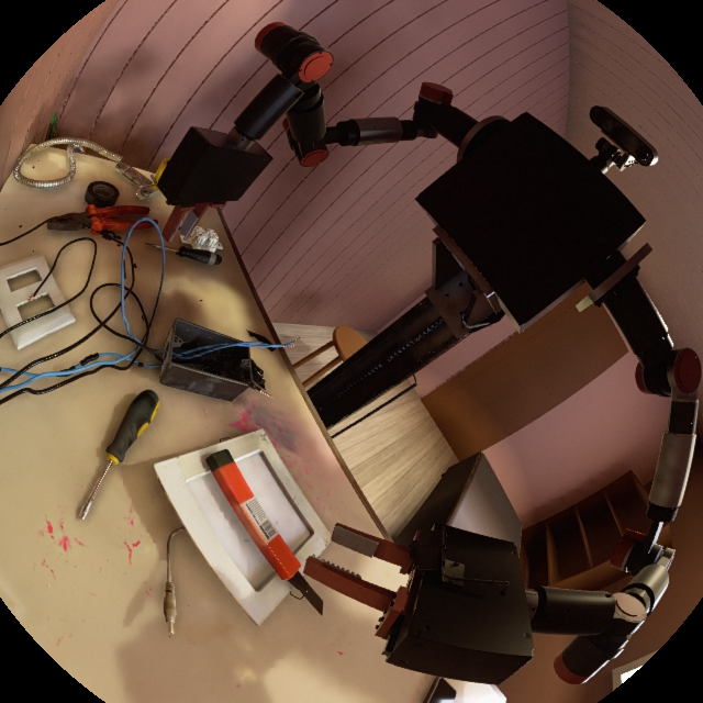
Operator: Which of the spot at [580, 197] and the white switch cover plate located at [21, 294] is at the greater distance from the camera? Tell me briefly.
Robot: The spot at [580, 197] is further away.
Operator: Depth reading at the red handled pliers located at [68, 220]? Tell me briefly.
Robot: I'd estimate 24.5 centimeters.
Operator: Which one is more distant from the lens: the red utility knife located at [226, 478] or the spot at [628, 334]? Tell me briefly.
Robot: Farther: the spot at [628, 334]
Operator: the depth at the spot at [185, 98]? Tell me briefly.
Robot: I'd say 50.3 centimeters.
